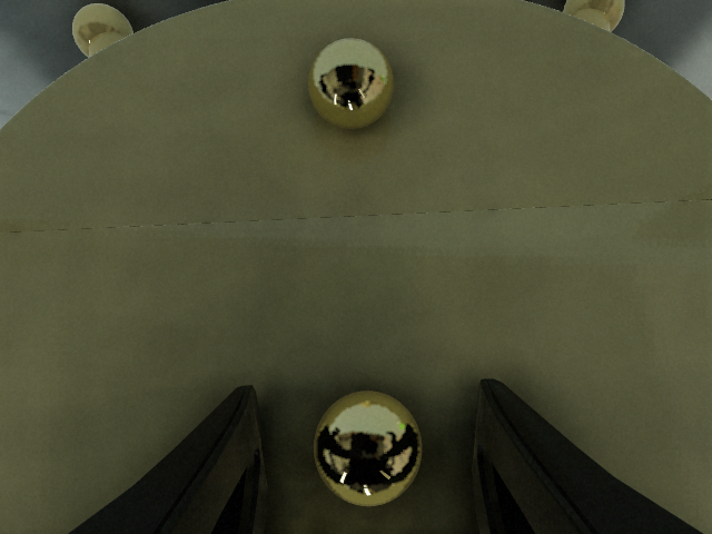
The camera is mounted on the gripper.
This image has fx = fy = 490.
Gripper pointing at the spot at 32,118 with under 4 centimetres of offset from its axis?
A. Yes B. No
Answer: B.
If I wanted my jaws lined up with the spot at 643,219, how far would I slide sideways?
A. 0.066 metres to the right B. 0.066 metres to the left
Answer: A.
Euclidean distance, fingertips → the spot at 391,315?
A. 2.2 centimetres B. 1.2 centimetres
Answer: A.
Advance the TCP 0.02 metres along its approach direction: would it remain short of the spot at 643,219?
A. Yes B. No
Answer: A.
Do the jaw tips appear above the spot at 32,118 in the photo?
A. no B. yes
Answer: A.
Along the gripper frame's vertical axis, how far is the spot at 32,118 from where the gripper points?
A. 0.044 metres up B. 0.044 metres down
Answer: A.
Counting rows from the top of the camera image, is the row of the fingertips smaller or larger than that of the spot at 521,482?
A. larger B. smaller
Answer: B.
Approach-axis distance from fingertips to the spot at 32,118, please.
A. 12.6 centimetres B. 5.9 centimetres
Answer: B.
